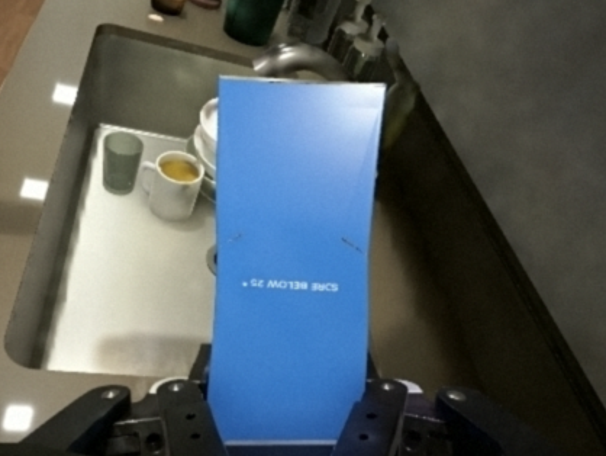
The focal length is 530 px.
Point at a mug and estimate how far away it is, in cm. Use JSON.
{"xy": [170, 179], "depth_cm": 89.8}
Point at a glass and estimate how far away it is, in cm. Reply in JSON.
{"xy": [118, 172], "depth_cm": 92.8}
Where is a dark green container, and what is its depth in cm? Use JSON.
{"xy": [244, 10], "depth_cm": 102.3}
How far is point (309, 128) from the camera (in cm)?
16.9
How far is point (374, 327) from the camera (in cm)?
62.9
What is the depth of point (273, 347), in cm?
16.3
